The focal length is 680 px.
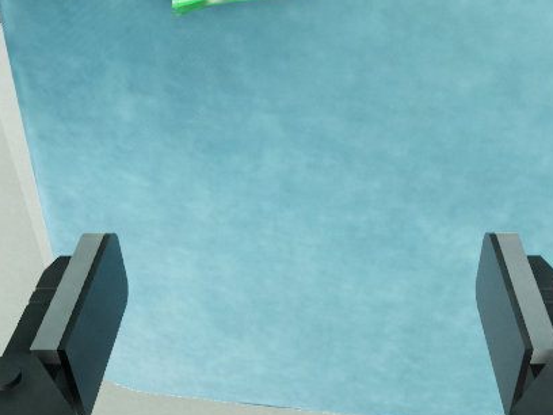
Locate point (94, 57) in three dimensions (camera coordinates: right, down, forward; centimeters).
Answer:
(-11.4, -9.4, 43.6)

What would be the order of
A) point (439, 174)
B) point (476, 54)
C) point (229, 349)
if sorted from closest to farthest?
point (476, 54), point (439, 174), point (229, 349)

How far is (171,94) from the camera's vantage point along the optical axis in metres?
0.448

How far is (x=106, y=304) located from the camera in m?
0.155

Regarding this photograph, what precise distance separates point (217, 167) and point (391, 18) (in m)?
0.164

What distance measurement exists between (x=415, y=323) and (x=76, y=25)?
35.2 cm

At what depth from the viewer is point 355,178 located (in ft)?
1.565

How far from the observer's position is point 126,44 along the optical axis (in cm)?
42.7

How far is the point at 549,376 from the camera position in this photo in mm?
119

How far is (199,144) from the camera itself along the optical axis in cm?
47.3

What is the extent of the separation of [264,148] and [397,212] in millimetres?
108

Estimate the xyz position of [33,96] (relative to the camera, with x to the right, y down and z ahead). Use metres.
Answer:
(-0.161, -0.073, 0.463)

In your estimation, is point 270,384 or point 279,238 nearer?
point 279,238

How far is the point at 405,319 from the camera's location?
573mm

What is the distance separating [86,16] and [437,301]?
34.0cm

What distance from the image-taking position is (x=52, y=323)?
5.37 inches

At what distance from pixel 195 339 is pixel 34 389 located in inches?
20.00

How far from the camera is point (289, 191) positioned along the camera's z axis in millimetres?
493

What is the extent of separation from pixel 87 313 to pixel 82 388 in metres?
0.015

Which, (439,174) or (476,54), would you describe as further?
(439,174)

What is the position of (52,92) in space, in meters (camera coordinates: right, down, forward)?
(-0.147, -0.076, 0.459)

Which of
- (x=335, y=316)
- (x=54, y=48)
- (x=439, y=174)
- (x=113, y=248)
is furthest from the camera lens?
(x=335, y=316)

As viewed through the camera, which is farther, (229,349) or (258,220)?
(229,349)
